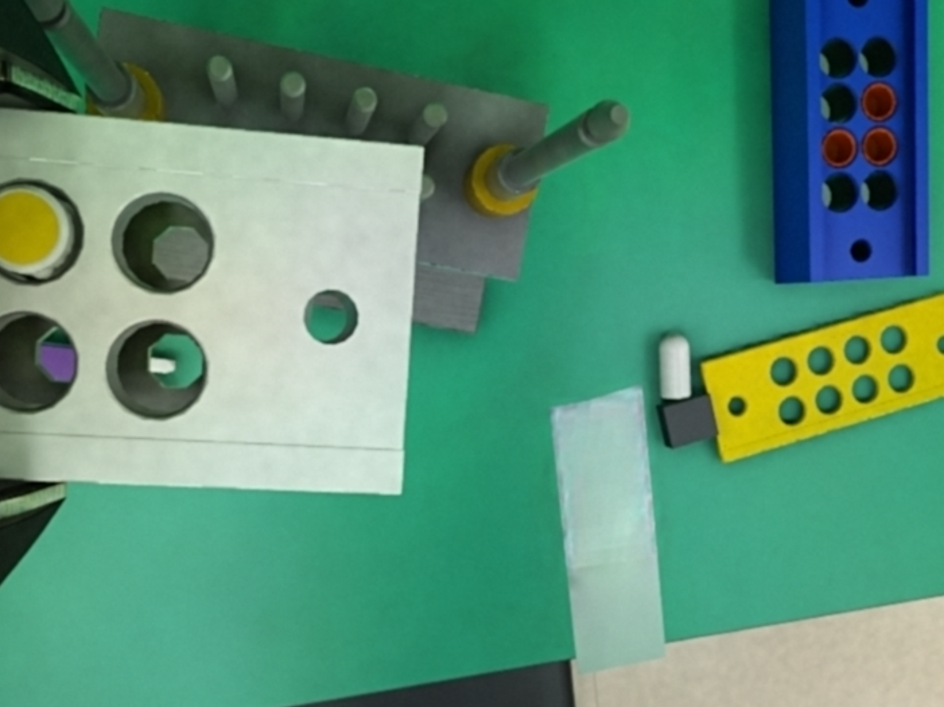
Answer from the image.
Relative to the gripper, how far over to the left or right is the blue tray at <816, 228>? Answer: From here, 232 mm right.
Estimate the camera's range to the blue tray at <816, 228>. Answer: It's about 420 mm away.
